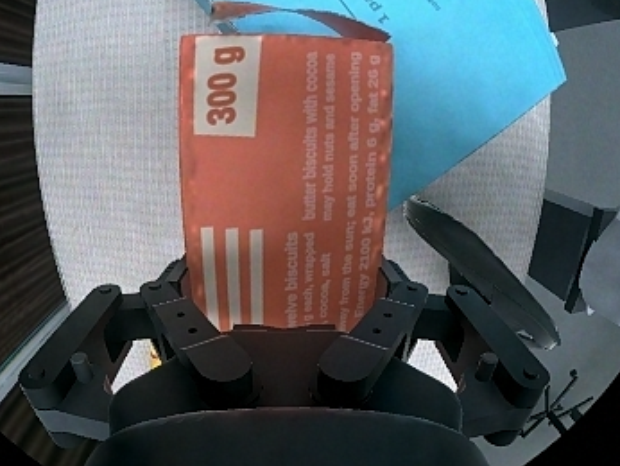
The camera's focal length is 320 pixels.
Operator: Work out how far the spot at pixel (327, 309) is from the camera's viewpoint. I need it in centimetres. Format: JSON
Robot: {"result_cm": 14.0}
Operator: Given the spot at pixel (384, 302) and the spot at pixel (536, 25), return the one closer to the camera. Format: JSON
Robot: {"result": "spot at pixel (384, 302)"}
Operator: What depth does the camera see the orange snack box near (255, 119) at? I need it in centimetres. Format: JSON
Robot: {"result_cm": 11.2}
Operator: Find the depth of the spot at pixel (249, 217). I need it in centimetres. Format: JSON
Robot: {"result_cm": 12.3}
